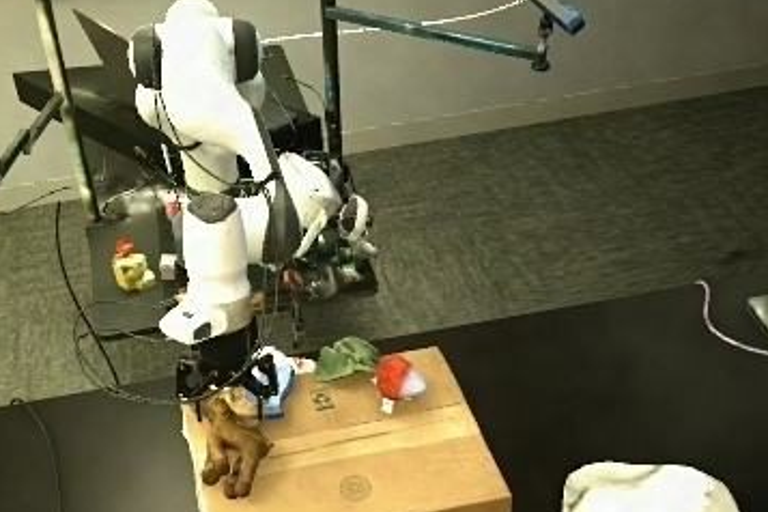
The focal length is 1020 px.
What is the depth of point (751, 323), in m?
2.167
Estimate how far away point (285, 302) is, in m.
2.167
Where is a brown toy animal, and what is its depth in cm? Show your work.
Position in the image: (235, 407)
Endpoints: (206, 442), (273, 444)
Size in the image = sqrt((273 - 206)^2 + (444 - 442)^2) = 67 px
True size ≈ 10.4 cm
Distance from the camera = focal length * true size / size in the image = 1020 * 10.4 / 67 = 158.3 cm
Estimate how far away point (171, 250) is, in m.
2.305
